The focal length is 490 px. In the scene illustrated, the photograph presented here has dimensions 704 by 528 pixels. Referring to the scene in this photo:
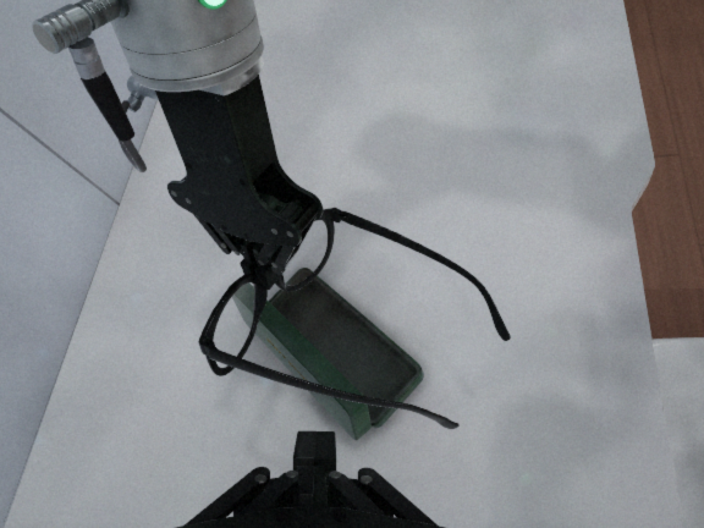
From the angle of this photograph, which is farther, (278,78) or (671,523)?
(278,78)

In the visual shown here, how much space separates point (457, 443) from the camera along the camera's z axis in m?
0.393

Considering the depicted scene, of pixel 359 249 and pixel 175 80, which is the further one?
pixel 359 249

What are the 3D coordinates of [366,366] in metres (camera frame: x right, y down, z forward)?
(0.012, 0.091, 0.440)

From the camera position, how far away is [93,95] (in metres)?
0.171

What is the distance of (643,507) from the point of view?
0.343 metres

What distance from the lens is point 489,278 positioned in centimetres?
44.7

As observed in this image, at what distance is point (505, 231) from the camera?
18.21 inches

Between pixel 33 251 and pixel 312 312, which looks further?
pixel 33 251

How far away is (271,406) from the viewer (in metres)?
0.450

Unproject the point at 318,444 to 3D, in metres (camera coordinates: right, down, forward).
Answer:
(-0.012, 0.065, 0.178)

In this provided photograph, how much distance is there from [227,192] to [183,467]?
1.021ft

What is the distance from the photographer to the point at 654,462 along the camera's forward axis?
353 mm

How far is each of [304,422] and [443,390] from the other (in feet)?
0.407

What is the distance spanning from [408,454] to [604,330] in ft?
0.604

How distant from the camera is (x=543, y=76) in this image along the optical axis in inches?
20.86

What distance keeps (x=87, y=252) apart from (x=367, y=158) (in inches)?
13.84

